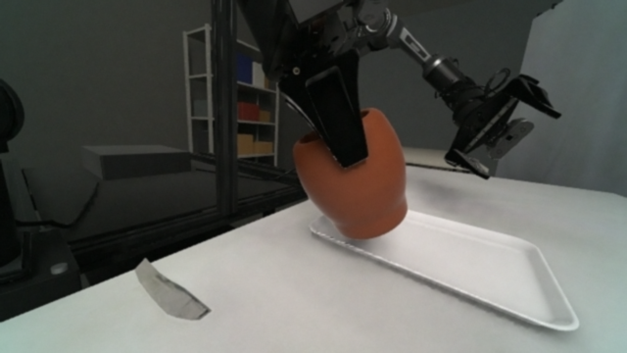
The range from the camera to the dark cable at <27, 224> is 10.3 in.
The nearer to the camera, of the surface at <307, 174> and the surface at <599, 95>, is the surface at <307, 174>.
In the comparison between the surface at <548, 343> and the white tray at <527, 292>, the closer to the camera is the surface at <548, 343>.
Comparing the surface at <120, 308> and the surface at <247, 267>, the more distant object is the surface at <247, 267>.
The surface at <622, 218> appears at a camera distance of 18.8 in.
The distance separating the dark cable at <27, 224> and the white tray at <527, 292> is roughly 21.8 in.
